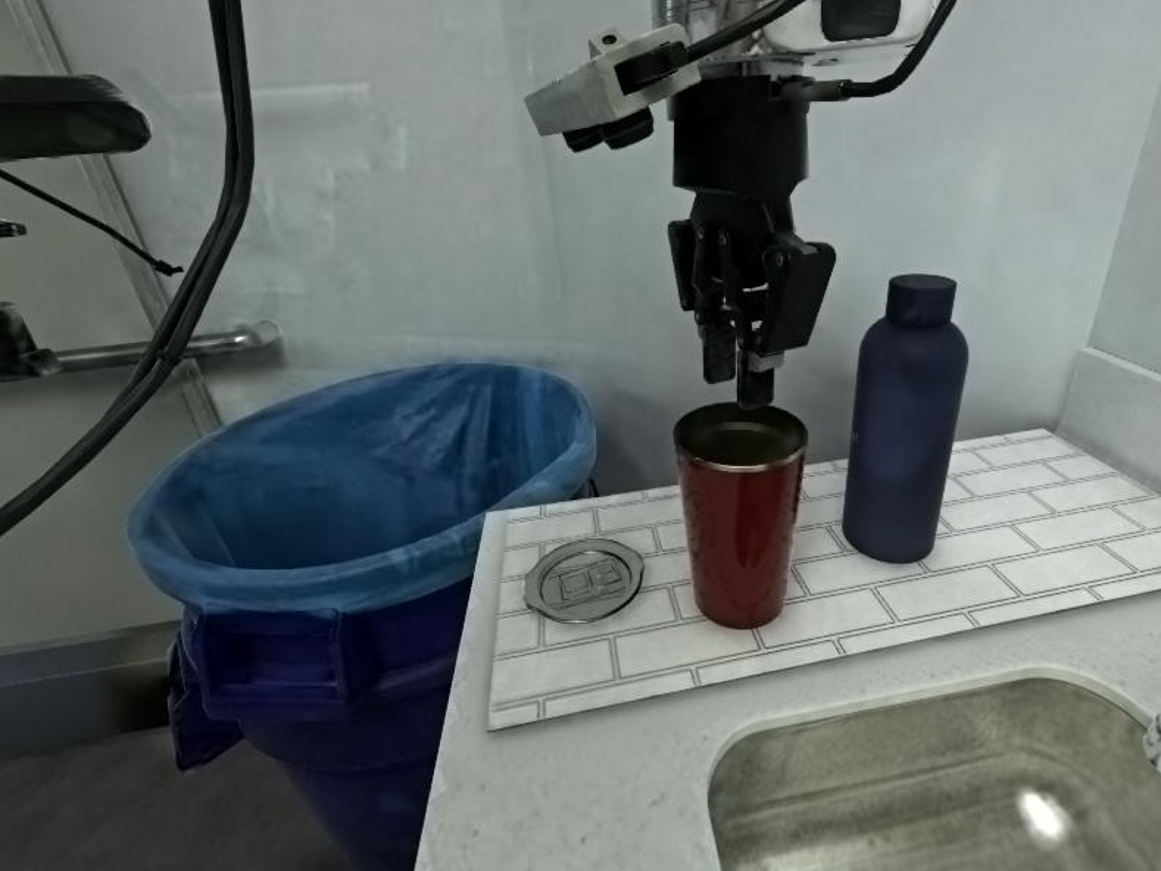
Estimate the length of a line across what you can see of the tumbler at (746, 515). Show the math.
Physical size ≈ 7.5 cm
Edges: (683, 515), (797, 515)
Size in pixels = 797 - 683 = 114 px
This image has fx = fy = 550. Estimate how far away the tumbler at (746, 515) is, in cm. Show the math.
Distance = focal length × physical size / size in pixels = 550 × 7.5 / 114 = 36.2 cm
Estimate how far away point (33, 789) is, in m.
1.188
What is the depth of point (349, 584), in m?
0.517
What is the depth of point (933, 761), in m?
0.395
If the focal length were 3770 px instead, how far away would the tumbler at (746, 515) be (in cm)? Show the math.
Distance = focal length × physical size / size in pixels = 3770 × 7.5 / 114 = 248.0 cm
